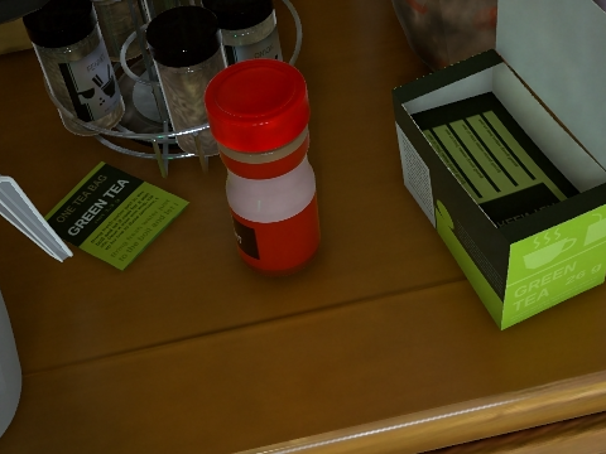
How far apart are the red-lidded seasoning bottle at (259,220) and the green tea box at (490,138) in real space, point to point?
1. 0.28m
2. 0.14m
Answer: 2
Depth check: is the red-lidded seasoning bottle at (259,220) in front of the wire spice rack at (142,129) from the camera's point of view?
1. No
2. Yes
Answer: 2
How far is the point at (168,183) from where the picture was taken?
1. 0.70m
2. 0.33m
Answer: 1
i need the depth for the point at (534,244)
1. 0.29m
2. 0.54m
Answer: 2
